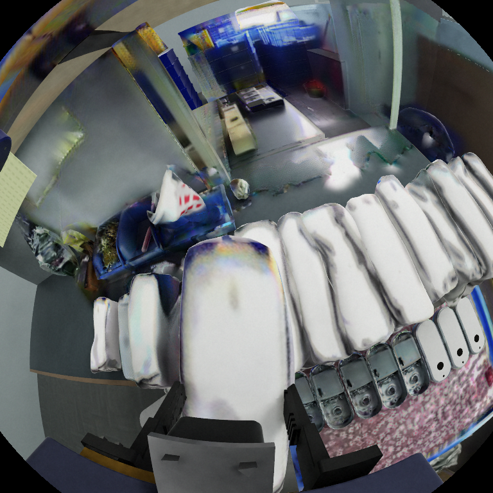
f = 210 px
Along the tool's pointing axis, how far past the tip is the wrapped packet @ x=398, y=287?
a: 6.1 in
b: 3.7 in
c: 1.3 in
d: 2.2 in
Answer: b
I'm aiming for the casing @ x=326, y=396: left or right from here?
a: left
b: right
Answer: b
From the wrist camera, does the wrapped packet @ x=398, y=287 show up left or right of the gripper?
a: left
b: right
Answer: b
Estimate depth: the casing @ x=326, y=396.
a: 14.6 in
b: 21.6 in
Answer: a
